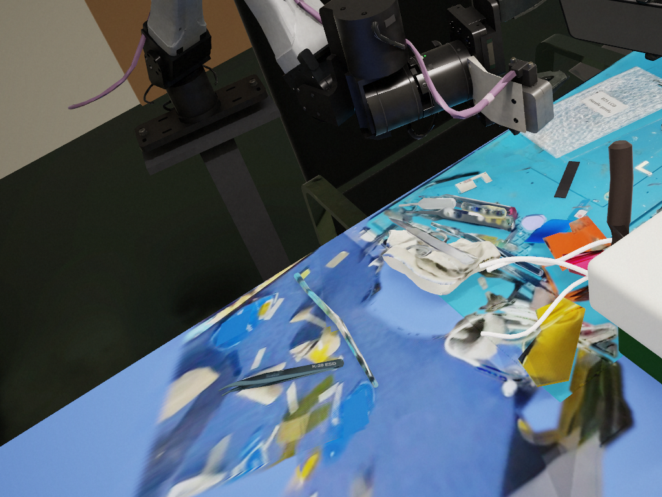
Between the steel scalpel at pixel (424, 234) and the spot at (155, 56), the greater distance from the camera belongs to the spot at (155, 56).
From the viewpoint of this photo, the spot at (606, 25) is 76.0 cm away.
Measured from the camera, the spot at (143, 127) is 105.3 cm away.
